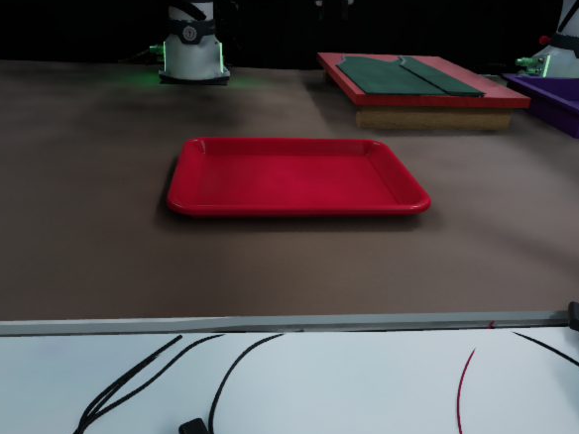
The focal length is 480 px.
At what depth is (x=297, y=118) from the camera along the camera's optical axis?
1015 millimetres

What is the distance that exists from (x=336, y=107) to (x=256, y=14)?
1.661ft

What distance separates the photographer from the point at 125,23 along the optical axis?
4.582ft

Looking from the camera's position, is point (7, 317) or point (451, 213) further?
point (451, 213)

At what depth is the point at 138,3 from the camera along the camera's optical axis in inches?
54.24

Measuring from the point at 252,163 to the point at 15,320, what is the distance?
1.398 feet

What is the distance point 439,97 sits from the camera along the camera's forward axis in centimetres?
93.7

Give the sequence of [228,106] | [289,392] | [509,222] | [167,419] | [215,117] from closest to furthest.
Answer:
1. [167,419]
2. [289,392]
3. [509,222]
4. [215,117]
5. [228,106]

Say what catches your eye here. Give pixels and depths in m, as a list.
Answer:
- red tray [354, 189]: 0.686 m
- tub [574, 106]: 0.970 m
- green sheet [413, 71]: 1.105 m
- board [495, 105]: 0.956 m

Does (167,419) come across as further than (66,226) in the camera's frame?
No

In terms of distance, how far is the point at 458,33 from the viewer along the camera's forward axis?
58.93 inches

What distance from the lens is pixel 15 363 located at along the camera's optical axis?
37.8 cm

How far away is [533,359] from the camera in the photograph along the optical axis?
1.338ft

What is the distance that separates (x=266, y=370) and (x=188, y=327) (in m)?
0.088

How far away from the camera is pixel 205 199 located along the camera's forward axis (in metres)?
0.636

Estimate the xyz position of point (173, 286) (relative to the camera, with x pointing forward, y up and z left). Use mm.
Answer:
(467, -69, 114)

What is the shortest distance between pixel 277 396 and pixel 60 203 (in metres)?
0.412

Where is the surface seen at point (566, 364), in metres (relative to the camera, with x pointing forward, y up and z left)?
(0.404, -0.126, -0.238)
